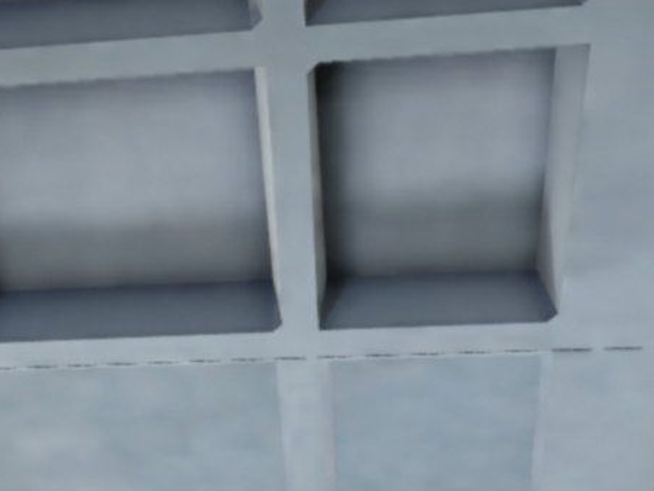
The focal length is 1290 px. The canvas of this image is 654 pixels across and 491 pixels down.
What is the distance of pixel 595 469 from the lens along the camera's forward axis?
8.8cm

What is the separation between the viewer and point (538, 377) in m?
0.084

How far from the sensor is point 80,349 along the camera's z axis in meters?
0.081

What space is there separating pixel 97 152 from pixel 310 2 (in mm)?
17

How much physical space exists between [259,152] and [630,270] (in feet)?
0.077

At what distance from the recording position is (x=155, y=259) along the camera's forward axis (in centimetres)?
8.3

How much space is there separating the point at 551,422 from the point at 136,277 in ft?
0.094

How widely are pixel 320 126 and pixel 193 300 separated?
15mm

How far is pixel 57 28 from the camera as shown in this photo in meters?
0.069

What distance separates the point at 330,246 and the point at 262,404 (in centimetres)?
1.2

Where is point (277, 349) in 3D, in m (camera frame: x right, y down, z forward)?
(-0.003, 0.007, 0.082)

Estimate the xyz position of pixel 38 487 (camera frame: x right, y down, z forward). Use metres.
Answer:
(-0.020, 0.017, 0.090)

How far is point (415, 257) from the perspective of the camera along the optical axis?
0.273 ft

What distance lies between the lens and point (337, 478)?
0.089 metres

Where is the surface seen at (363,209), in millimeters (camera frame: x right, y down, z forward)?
(2, -2, 81)

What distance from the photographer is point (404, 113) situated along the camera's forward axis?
0.077 metres

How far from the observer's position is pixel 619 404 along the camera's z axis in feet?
0.277
